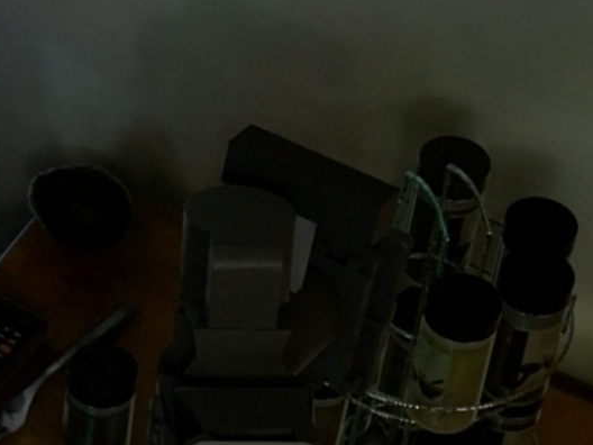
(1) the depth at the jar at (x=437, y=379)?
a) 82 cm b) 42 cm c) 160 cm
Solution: c
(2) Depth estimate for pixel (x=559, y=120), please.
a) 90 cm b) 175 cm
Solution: b
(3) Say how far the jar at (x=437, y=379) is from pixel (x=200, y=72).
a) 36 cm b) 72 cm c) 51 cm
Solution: a
